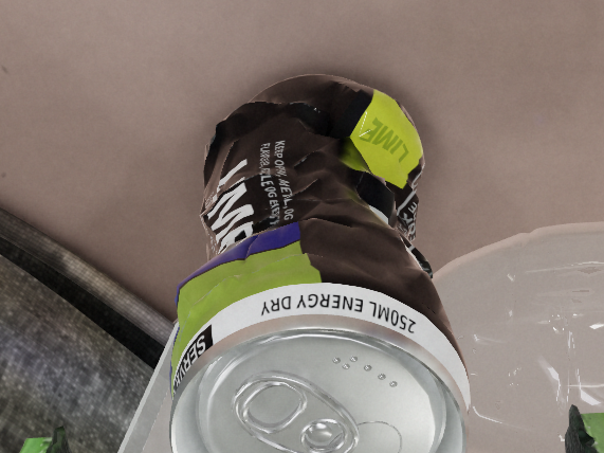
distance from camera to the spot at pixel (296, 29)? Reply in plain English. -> 26.4 cm or so.
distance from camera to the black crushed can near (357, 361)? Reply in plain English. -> 15.9 cm or so.
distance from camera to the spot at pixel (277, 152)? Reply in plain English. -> 22.4 cm or so.
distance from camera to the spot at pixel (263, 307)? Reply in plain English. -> 15.7 cm or so.
